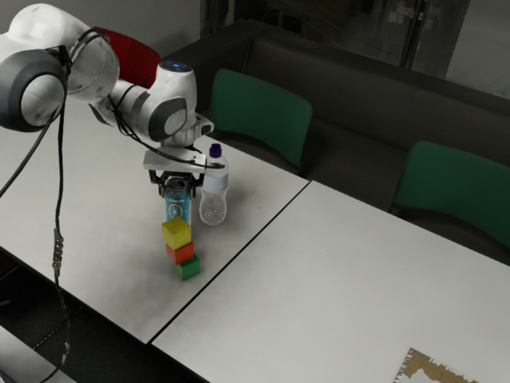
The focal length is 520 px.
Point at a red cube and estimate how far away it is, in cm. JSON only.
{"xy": [180, 253], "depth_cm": 123.4}
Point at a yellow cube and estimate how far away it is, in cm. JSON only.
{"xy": [175, 232], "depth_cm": 119.6}
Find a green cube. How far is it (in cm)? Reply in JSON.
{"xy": [189, 270], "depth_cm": 126.9}
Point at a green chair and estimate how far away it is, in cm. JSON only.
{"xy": [462, 184], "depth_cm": 181.5}
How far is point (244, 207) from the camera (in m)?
1.515
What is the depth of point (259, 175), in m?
1.640
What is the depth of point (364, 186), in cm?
221.0
